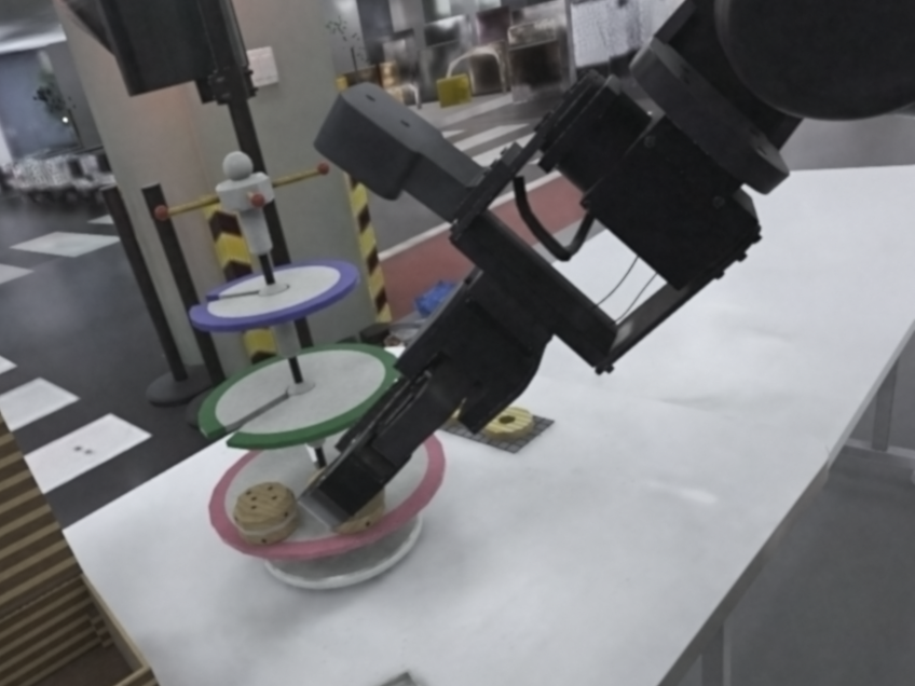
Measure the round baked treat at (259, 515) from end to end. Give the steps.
True size ~ 5.2 cm
Edges: (236, 524), (297, 503)
Apparent size = sqrt((297 - 236)**2 + (524 - 503)**2) = 65 px
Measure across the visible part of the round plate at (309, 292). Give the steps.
True size ~ 13.7 cm
Edges: (191, 319), (359, 274)
Apparent size = sqrt((359 - 191)**2 + (319 - 274)**2) = 174 px
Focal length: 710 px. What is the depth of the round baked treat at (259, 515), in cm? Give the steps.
Depth = focal length * true size / apparent size = 710 * 5.2 / 65 = 56.8 cm
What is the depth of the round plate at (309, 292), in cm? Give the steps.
Depth = focal length * true size / apparent size = 710 * 13.7 / 174 = 55.9 cm
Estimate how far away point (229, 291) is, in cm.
60.4
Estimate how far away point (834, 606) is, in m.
1.398
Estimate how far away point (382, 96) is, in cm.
34.4
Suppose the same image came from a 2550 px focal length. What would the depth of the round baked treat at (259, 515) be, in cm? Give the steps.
Depth = focal length * true size / apparent size = 2550 * 5.2 / 65 = 204.0 cm
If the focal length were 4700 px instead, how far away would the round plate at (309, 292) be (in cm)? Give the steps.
Depth = focal length * true size / apparent size = 4700 * 13.7 / 174 = 370.1 cm
